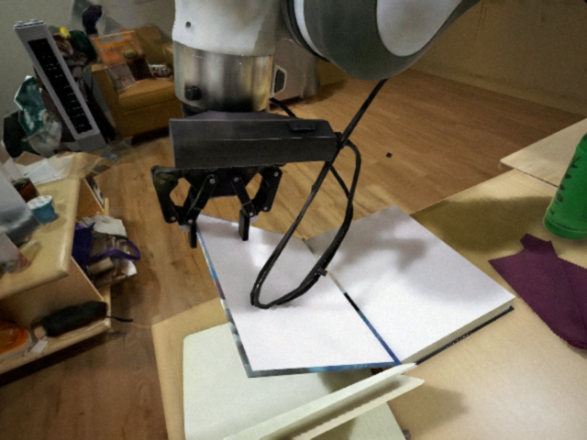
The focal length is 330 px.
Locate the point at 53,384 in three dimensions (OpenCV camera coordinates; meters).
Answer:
(-0.905, 0.621, 1.234)

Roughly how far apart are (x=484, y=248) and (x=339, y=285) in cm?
25.2

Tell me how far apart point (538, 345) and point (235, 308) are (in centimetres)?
36.3

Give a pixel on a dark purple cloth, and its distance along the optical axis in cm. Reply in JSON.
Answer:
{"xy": [571, 306], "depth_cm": 40.2}

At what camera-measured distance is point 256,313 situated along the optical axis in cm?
30.8

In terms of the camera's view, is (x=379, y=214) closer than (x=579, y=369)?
No

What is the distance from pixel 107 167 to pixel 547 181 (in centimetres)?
178.0

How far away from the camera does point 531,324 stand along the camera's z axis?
40.7cm

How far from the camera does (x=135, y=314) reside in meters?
1.45

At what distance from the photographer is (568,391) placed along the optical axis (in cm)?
34.3

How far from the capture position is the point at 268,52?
0.909 feet

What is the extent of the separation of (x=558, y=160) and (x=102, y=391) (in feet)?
5.19

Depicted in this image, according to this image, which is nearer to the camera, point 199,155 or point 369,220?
point 199,155

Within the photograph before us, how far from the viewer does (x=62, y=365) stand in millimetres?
1294

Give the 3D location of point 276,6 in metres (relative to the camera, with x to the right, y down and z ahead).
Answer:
(-0.014, -0.176, 0.268)

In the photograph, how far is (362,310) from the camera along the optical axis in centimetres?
41.8

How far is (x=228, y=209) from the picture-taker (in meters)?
2.01

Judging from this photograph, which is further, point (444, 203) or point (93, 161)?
point (93, 161)
